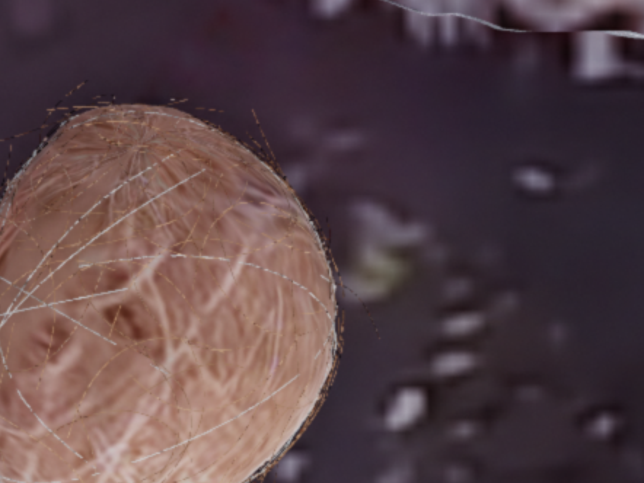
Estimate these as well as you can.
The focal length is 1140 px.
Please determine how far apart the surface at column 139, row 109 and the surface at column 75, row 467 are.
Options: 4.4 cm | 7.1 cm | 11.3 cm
7.1 cm
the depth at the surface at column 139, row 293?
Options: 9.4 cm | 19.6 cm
19.6 cm
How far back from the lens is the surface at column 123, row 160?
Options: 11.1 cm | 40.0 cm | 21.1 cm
21.1 cm
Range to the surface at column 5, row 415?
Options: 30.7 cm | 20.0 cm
20.0 cm
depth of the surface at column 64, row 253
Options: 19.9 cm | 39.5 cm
19.9 cm
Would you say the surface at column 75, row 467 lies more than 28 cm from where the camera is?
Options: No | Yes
No
